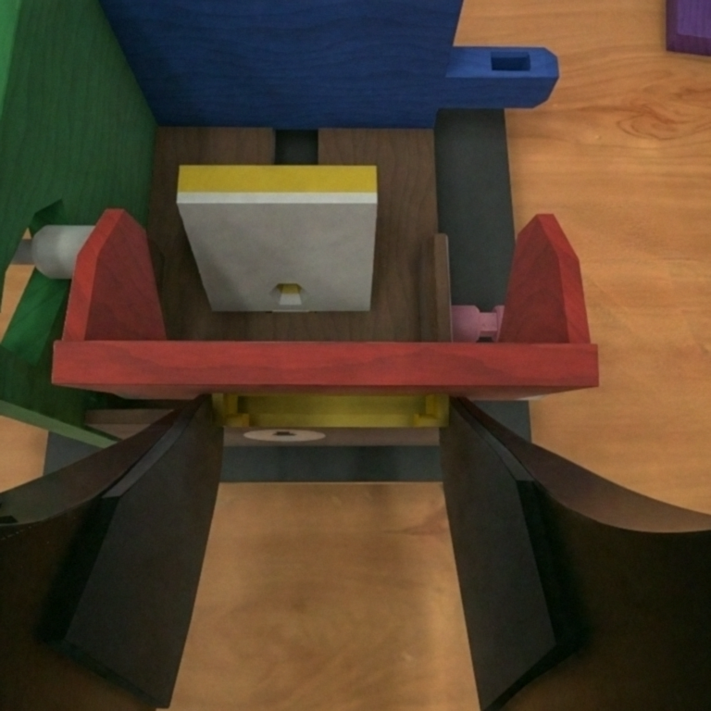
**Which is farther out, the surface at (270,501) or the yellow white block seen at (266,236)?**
The surface at (270,501)

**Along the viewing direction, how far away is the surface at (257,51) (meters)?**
Around 0.184 m

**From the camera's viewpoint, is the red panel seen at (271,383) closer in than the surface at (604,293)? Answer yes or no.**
Yes

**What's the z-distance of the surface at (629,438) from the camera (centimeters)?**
Around 21.5 cm

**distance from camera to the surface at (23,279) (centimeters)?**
Around 22.7 cm

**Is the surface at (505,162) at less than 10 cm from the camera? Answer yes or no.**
No

